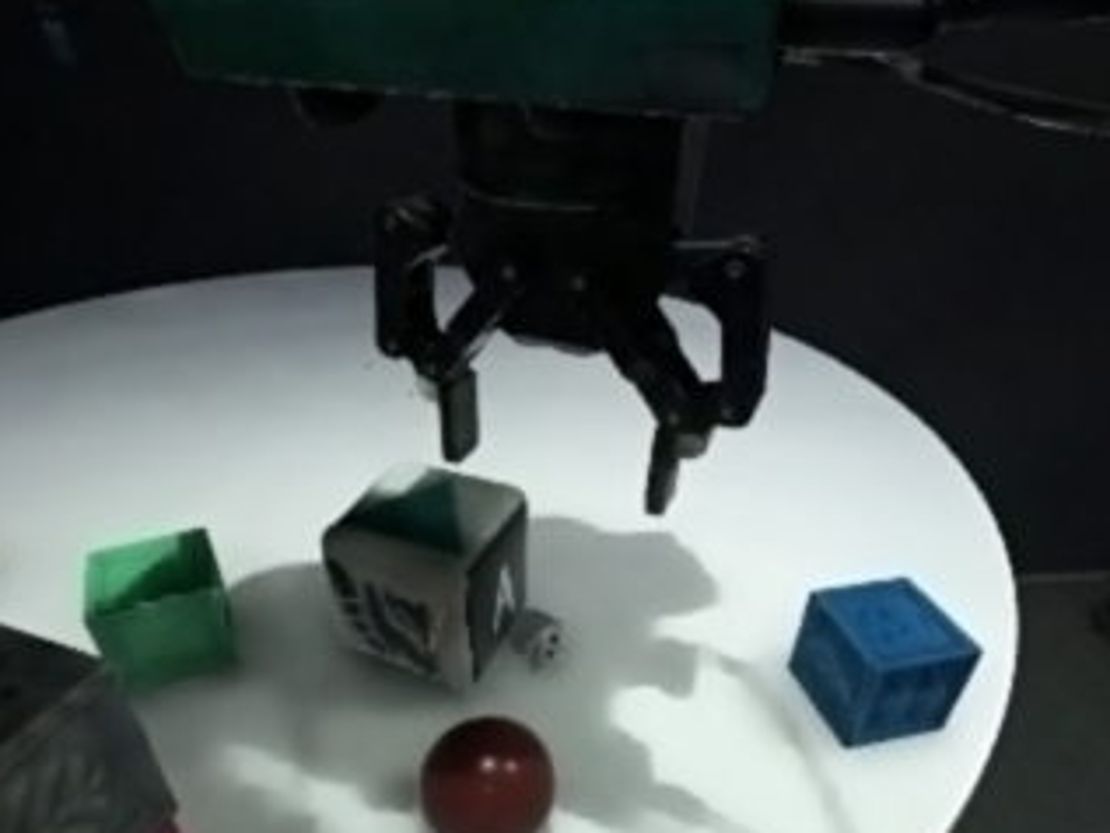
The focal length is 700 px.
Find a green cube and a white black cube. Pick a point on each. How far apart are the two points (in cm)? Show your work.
Green cube: pixel (145, 617), depth ≈ 32.8 cm
White black cube: pixel (439, 589), depth ≈ 31.1 cm
Gap across the image ≈ 14.2 cm
Depth gap = 32.8 - 31.1 = 1.7 cm
Distance = √(gap across the image² + depth gap²) = √(14.2² + 1.7²) = 14.3 cm
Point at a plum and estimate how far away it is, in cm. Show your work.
Location: (509, 789)
Edge pixels: (417, 787), (556, 787)
Size in the image = 556 - 417 = 139 px
Actual size ≈ 5.3 cm
Distance = focal length · actual size / size in the image = 700 · 5.3 / 139 = 26.7 cm
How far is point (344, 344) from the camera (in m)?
0.74
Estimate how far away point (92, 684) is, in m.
0.14
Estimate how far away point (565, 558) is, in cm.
44.4
